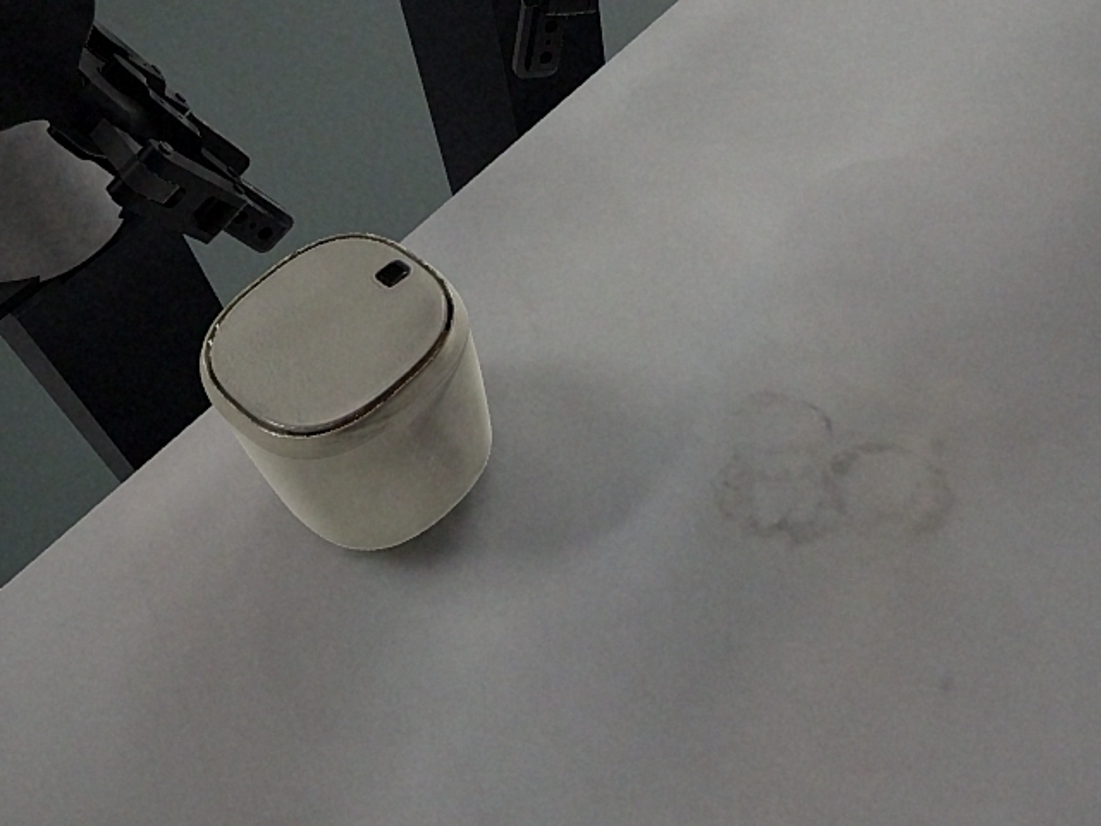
lens-to-cream trash bin near column 325, row 401 distance (centimeters) = 58
the cream trash bin near column 325, row 401 real width (centimeters) = 14
